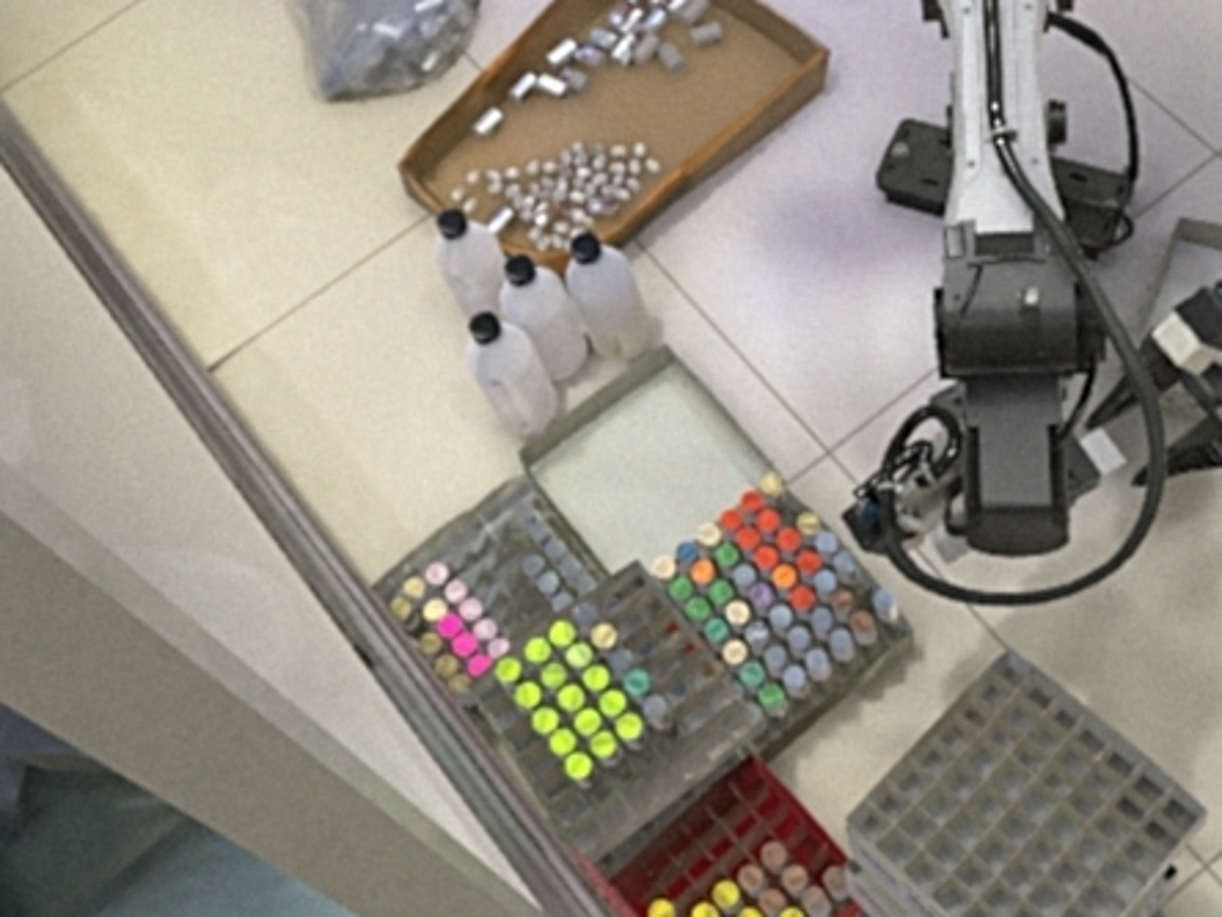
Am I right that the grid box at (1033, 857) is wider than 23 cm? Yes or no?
no
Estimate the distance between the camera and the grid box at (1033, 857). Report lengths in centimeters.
103
